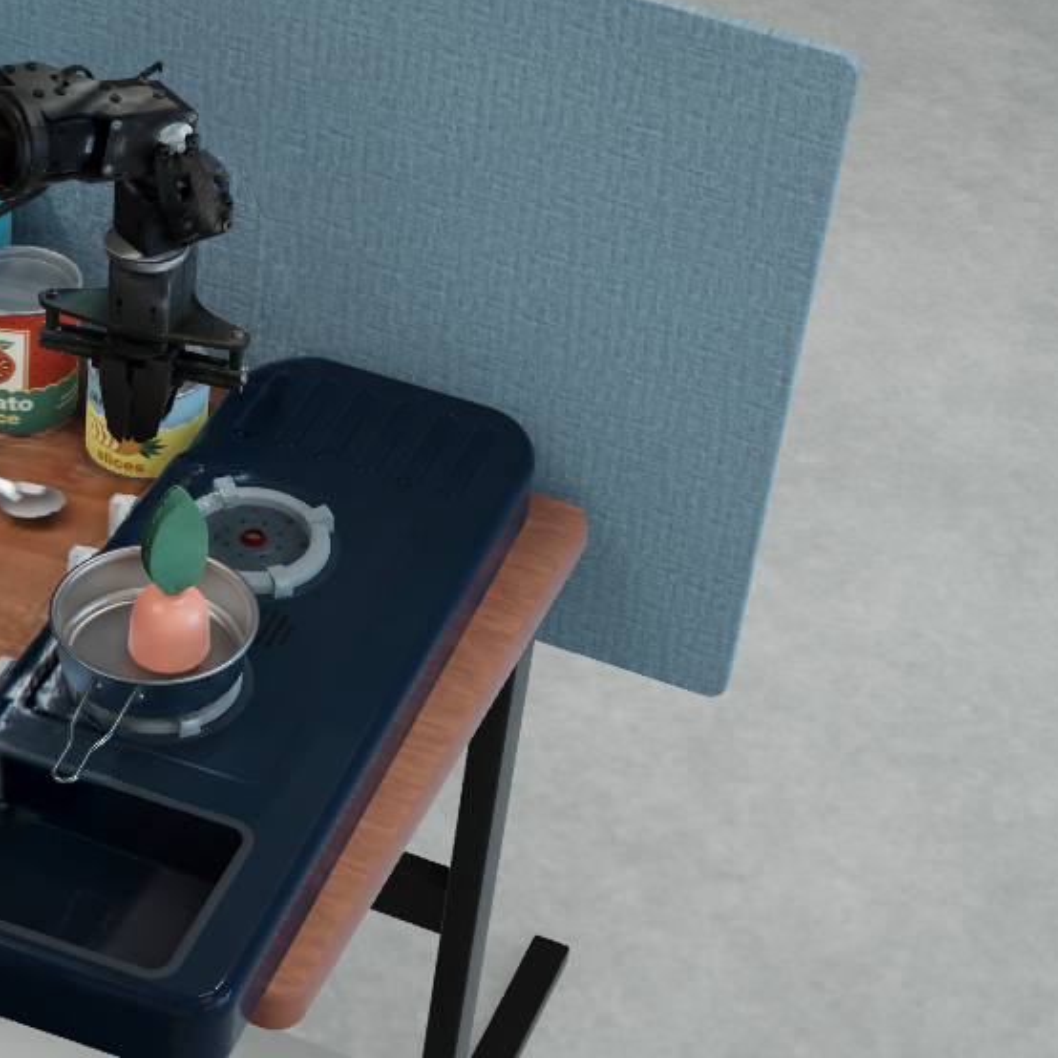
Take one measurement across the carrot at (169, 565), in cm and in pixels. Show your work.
True size: about 9.0 cm
Endpoints: (169, 488), (169, 671)
Size in the image = 671 - 488 = 183 px
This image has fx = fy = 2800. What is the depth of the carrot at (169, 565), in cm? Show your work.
Depth = focal length * true size / size in the image = 2800 * 9.0 / 183 = 137.7 cm
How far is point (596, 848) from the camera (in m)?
2.315
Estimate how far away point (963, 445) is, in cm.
285.6
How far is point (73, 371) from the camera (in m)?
1.554
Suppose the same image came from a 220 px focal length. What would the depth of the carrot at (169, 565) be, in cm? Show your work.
Depth = focal length * true size / size in the image = 220 * 9.0 / 183 = 10.8 cm
